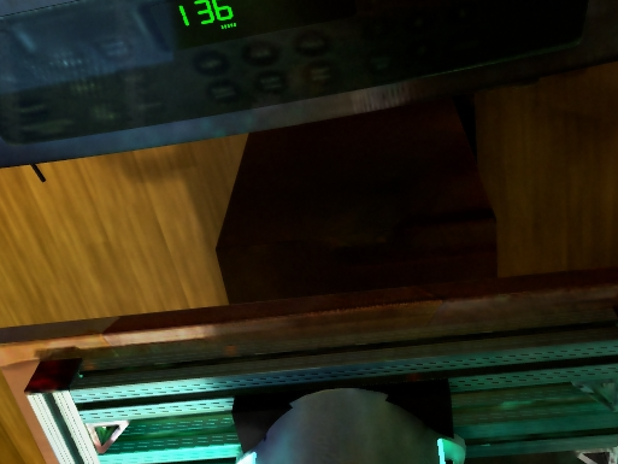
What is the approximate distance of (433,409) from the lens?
1.779 ft

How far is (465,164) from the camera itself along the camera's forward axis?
0.945 m

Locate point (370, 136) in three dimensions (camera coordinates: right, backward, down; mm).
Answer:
(91, -1072, -141)

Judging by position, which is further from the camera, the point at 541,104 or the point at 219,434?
the point at 541,104

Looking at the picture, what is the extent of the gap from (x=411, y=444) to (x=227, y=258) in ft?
1.299

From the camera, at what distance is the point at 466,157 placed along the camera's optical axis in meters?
0.963

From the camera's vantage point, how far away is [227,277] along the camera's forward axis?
0.873m

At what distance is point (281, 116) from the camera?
0.396 meters

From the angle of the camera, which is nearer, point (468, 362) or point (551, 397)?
point (468, 362)

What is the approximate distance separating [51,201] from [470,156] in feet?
2.845

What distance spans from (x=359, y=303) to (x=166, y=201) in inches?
35.89

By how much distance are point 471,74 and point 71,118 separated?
0.213 meters

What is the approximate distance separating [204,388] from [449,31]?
0.344 meters

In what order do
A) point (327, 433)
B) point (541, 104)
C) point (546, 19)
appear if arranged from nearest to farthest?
point (546, 19) → point (327, 433) → point (541, 104)

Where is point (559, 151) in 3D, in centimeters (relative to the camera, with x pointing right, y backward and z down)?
(46.1, -132.8, -14.8)

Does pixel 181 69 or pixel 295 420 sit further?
pixel 295 420

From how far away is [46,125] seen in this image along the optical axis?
0.390 metres

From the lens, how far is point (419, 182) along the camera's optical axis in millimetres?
921

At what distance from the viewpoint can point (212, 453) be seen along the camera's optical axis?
23.71 inches

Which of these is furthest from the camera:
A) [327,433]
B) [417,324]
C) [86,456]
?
[86,456]

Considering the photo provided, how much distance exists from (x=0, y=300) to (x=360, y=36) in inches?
56.09

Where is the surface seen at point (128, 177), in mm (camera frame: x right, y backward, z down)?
(-351, -1396, -105)

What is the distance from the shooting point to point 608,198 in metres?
1.372
